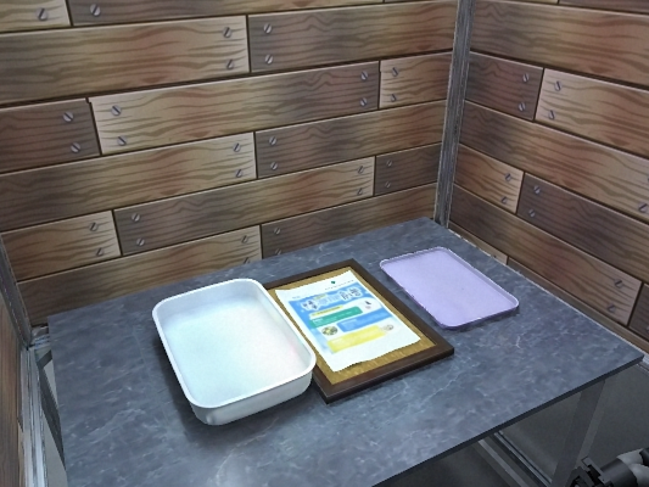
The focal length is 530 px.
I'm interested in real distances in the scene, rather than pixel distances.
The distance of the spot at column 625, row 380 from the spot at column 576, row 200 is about 1.2 metres.
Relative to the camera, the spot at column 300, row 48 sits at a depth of 1.2 metres.
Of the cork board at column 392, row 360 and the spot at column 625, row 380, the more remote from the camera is the spot at column 625, row 380.
